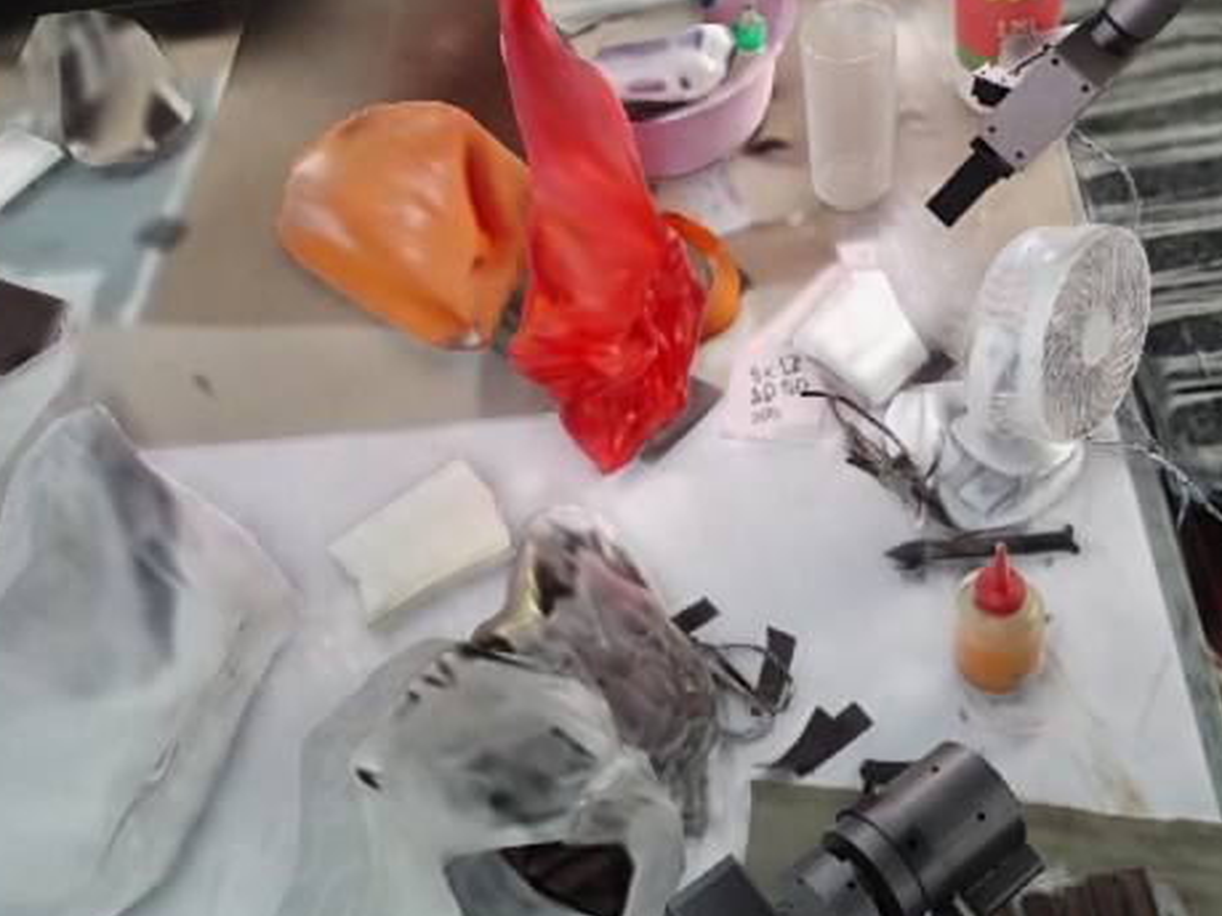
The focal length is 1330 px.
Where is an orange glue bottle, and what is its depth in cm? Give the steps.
Position in the image: (983, 643)
Endpoints: (951, 631), (1046, 631)
Size in pixels = 1046 - 951 = 95 px
Real size ≈ 6.3 cm
Distance from the camera = focal length * real size / size in pixels = 1330 * 6.3 / 95 = 88.2 cm
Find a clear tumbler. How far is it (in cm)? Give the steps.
Position in the image: (837, 91)
Endpoints: (847, 0), (847, 209)
Size in pixels = 209 - 0 = 209 px
Real size ≈ 19.5 cm
Distance from the camera = focal length * real size / size in pixels = 1330 * 19.5 / 209 = 124.1 cm
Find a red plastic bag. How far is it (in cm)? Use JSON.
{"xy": [608, 294], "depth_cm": 98.4}
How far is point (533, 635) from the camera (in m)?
0.935
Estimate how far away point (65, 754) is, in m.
0.880
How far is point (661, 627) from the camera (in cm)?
97.5
